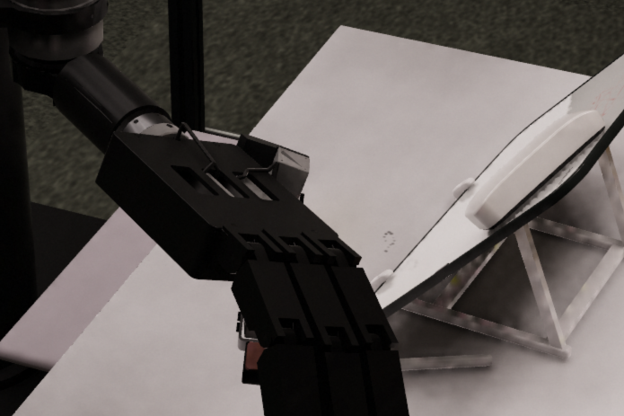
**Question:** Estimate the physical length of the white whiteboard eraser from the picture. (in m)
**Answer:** 0.13 metres.

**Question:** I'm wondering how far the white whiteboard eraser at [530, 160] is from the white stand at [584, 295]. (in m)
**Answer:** 0.27 metres.

